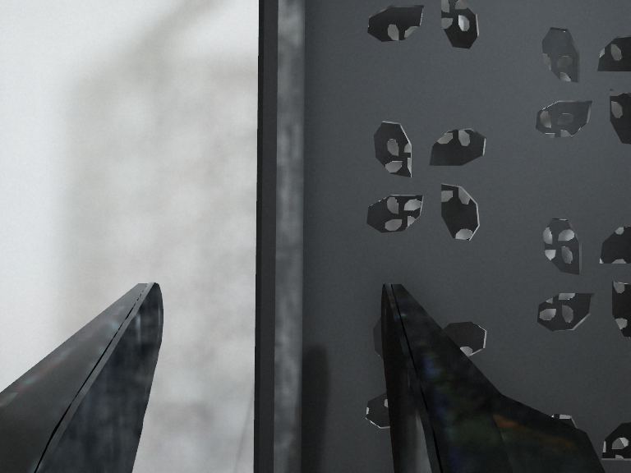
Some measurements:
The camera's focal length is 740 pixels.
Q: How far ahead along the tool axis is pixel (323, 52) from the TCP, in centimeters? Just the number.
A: 3.4
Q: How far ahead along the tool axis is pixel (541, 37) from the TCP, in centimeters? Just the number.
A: 3.5
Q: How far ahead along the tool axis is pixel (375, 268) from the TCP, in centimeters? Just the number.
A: 1.8
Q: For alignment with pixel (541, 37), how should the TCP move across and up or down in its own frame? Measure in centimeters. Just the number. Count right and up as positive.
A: (+3.9, +2.4)
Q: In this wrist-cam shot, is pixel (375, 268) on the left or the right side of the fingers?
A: right
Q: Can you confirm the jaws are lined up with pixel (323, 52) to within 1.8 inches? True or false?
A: true
